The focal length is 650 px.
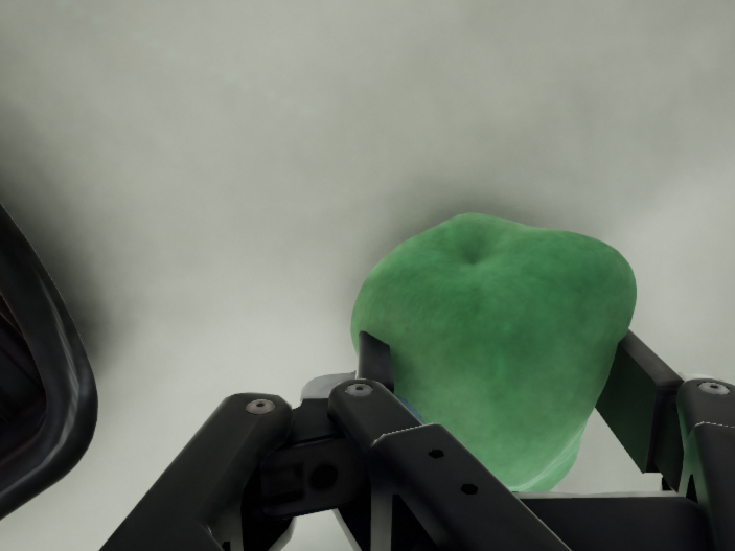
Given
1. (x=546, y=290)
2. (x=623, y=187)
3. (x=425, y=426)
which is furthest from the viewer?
(x=623, y=187)

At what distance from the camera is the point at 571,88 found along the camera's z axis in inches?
6.99

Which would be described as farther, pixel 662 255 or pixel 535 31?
pixel 662 255

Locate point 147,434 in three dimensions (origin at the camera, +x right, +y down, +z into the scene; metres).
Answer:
(-0.071, 0.051, 0.207)

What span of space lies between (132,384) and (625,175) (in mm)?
161

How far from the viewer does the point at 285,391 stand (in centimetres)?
20.3

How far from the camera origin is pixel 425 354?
5.53 inches

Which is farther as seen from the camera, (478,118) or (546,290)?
(478,118)

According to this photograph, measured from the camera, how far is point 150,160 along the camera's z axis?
180 millimetres

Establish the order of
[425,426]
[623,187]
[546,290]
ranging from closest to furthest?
[425,426], [546,290], [623,187]

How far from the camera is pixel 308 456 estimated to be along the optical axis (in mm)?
114

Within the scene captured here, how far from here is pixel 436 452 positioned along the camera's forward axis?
0.311 ft

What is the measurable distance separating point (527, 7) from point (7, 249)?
145 mm

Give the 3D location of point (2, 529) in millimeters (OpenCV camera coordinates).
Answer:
(-124, 87, 217)

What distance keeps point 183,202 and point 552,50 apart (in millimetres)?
110

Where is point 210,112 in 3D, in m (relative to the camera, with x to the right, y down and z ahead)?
(-0.043, -0.045, 0.177)

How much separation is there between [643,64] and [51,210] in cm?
16.9

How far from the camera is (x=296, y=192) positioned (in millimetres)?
184

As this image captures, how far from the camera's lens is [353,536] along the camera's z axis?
11.5cm

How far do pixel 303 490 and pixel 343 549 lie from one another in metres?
0.121

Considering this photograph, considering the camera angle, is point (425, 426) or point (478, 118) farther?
point (478, 118)

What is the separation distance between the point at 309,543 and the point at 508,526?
6.30 inches

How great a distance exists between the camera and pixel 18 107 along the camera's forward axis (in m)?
0.175
